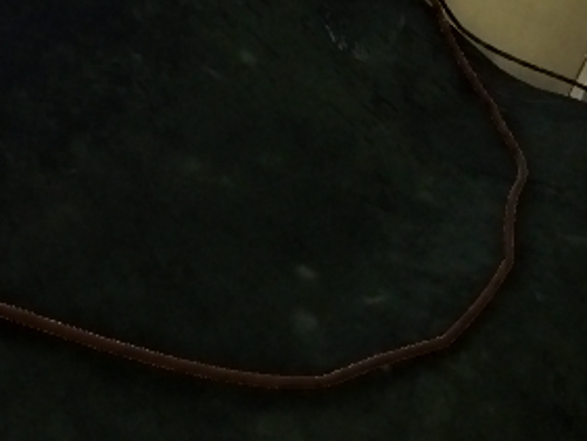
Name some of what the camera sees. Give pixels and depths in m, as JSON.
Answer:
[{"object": "red cable", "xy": [456, 333], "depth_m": 0.353}]

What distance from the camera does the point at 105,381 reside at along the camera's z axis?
0.308 meters

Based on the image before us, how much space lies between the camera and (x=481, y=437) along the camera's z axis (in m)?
0.335

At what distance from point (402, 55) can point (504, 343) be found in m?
0.152

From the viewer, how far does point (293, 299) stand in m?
0.352

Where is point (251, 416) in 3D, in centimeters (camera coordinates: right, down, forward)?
(-1.2, 5.9, 31.9)

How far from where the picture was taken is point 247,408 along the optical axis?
32.0 cm

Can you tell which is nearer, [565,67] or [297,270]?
[297,270]

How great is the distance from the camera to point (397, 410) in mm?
332

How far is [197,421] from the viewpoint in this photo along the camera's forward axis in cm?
31.2

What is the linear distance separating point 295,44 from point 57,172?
0.422 feet

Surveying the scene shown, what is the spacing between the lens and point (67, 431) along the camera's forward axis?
295 millimetres

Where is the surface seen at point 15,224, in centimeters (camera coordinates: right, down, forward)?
(-8.4, 0.1, 32.1)

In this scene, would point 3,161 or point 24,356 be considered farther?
point 3,161

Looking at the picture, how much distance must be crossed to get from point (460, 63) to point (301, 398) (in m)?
0.201

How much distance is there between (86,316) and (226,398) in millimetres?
49

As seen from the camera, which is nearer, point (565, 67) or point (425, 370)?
point (425, 370)

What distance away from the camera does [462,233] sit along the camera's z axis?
15.63 inches
